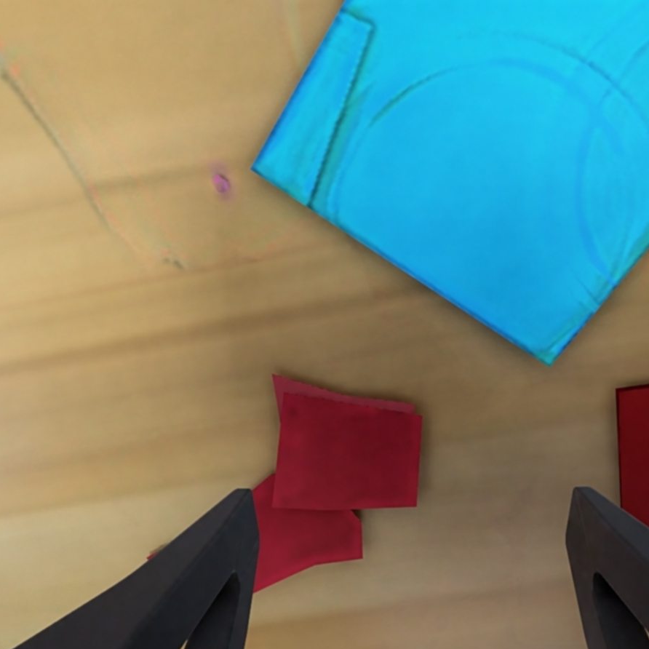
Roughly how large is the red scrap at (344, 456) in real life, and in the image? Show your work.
Actual size: about 4.0 cm
Opposite edges: (278, 449), (419, 464)
Size in pixels = sqrt((419 - 278)^2 + (464 - 449)^2) = 142 px
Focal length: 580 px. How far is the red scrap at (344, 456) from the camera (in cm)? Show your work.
Distance from the camera = focal length * actual size / size in pixels = 580 * 4.0 / 142 = 16.3 cm
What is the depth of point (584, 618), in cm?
9.9
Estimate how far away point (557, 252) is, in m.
0.142
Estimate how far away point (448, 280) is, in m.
0.145
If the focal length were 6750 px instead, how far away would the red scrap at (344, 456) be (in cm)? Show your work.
Distance from the camera = focal length * actual size / size in pixels = 6750 * 4.0 / 142 = 190.1 cm
